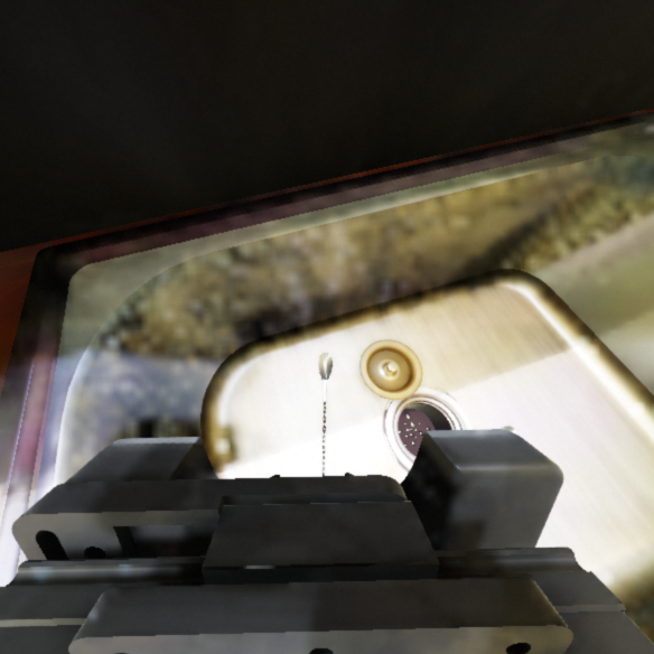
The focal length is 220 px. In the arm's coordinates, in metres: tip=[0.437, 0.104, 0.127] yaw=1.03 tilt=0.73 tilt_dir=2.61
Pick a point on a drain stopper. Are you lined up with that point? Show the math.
Drain stopper: pixel (386, 373)
Going straight down, the gripper lands at: (312, 461)
Gap right in the image ~ 0.103 m
Gap up in the image ~ 0.101 m
Image right, in the arm's axes = (cos(yaw), sin(yaw)) = (cos(1.03), sin(1.03)) = (0.515, 0.857)
Image up, in the arm's axes = (-sin(yaw), cos(yaw)) = (-0.857, 0.515)
Move = gap right * image right + gap up * image up = 0.103 * (0.515, 0.857) + 0.101 * (-0.857, 0.515) = (-0.034, 0.140) m
Target = tip + move = (0.437, 0.104) + (-0.034, 0.140) = (0.403, 0.244) m
Length of the move = sqrt((-0.034)**2 + 0.140**2) = 0.144 m
Lined up (within 0.02 m)? 0.144 >= 0.02, so no
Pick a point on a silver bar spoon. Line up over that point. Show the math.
Silver bar spoon: pixel (325, 363)
Going straight down, the gripper lands at: (312, 461)
Gap right in the image ~ 0.022 m
Gap up in the image ~ 0.119 m
Image right, in the arm's axes = (cos(yaw), sin(yaw)) = (cos(1.03), sin(1.03)) = (0.515, 0.857)
Image up, in the arm's axes = (-sin(yaw), cos(yaw)) = (-0.857, 0.515)
Move = gap right * image right + gap up * image up = 0.022 * (0.515, 0.857) + 0.119 * (-0.857, 0.515) = (-0.091, 0.080) m
Target = tip + move = (0.437, 0.104) + (-0.091, 0.080) = (0.346, 0.184) m
Length of the move = sqrt((-0.091)**2 + 0.080**2) = 0.121 m
Already lined up (within 0.02 m)? 0.121 >= 0.02, so no
